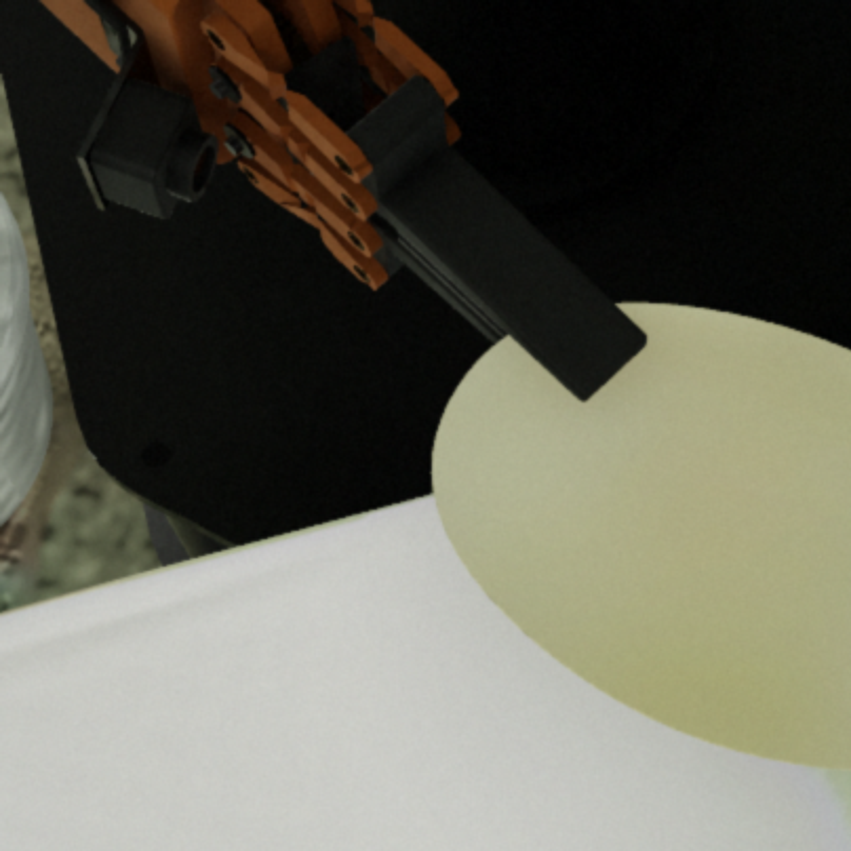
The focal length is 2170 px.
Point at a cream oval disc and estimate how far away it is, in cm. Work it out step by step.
Location: (723, 599)
Opposite edges: (680, 730), (835, 343)
Size in pixels = sqrt((835 - 680)**2 + (730 - 343)**2) = 417 px
Real size ~ 10.1 cm
Distance from the camera = focal length * real size / size in pixels = 2170 * 10.1 / 417 = 52.6 cm
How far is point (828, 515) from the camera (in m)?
0.502
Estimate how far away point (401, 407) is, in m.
0.952
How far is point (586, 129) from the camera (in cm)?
96.8
